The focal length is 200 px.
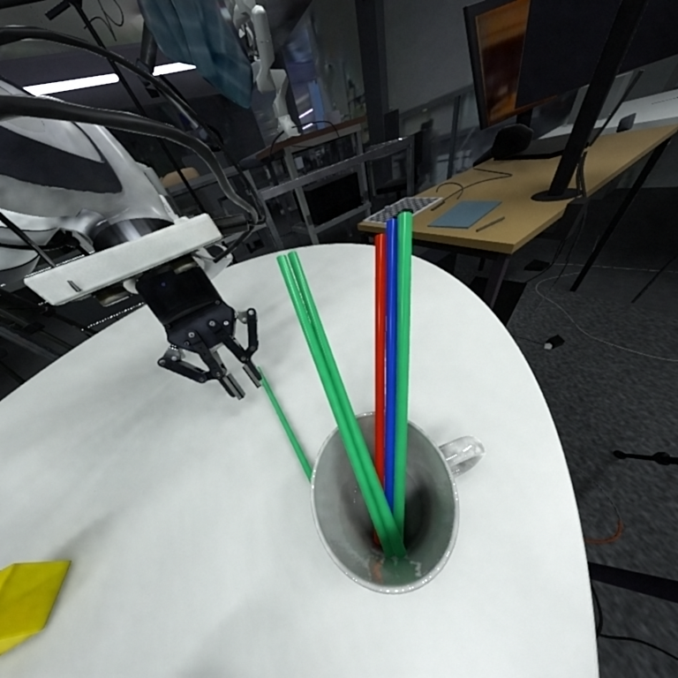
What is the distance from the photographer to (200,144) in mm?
90

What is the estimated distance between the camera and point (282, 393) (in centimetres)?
31.9

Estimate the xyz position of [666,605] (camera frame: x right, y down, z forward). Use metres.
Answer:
(0.811, 0.660, 0.492)

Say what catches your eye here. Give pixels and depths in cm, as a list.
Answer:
- blue straw (391, 223): 13.0 cm
- red straw (379, 301): 14.0 cm
- green straw (297, 450): 24.2 cm

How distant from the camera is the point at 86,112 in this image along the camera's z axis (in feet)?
0.244

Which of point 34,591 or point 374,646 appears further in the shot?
point 34,591

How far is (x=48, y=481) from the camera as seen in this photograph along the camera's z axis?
311 millimetres

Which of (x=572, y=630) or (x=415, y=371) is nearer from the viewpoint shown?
(x=572, y=630)

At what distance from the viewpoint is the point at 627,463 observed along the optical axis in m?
0.676

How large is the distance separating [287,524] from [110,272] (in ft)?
0.911

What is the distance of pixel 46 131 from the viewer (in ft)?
0.496

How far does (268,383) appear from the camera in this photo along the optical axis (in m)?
0.341

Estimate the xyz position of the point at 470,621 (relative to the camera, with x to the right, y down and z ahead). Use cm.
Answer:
(9.2, 19.8, 13.9)

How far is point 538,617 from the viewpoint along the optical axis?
0.440 ft

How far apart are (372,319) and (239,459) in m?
0.308

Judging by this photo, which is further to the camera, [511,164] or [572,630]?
[511,164]

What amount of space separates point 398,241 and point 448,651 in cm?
27.4

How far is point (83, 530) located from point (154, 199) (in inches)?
16.33
